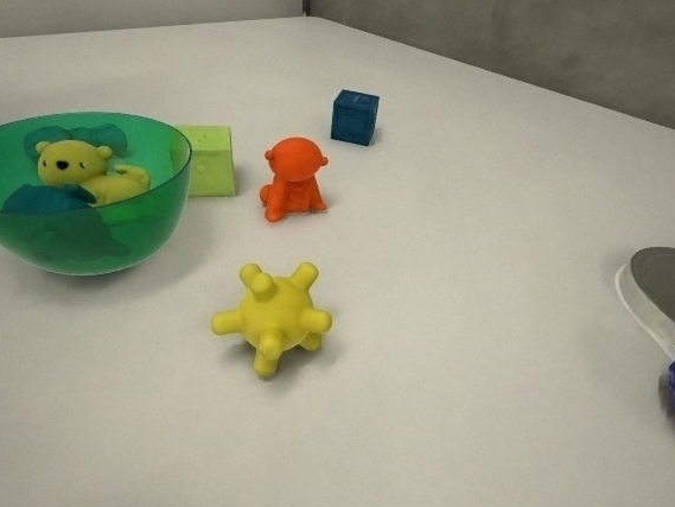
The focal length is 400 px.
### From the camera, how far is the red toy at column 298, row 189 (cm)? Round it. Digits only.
39

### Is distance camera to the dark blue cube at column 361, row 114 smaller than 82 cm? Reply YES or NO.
YES

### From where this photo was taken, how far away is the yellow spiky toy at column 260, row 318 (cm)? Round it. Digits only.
25

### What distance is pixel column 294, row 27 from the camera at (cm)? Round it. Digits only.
105

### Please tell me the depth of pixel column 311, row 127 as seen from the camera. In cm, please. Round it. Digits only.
58

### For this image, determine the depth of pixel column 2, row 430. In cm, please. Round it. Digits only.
23

